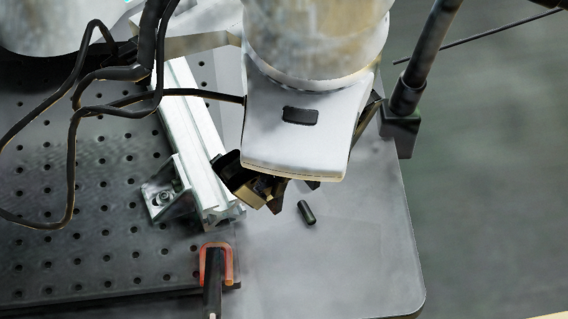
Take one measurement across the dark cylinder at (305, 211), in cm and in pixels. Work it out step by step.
Physical size ≈ 2.5 cm
Edge pixels: (299, 200), (313, 224)
Size in the image = √((313 - 299)² + (224 - 200)²) = 28 px
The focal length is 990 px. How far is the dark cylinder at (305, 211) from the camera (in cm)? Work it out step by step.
Distance = focal length · physical size / size in the image = 990 · 2.5 / 28 = 88.4 cm
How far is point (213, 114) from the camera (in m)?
0.941
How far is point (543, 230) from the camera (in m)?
1.738
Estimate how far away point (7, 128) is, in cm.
93.9
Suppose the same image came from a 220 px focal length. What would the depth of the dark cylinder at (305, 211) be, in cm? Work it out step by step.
Distance = focal length · physical size / size in the image = 220 · 2.5 / 28 = 19.6 cm
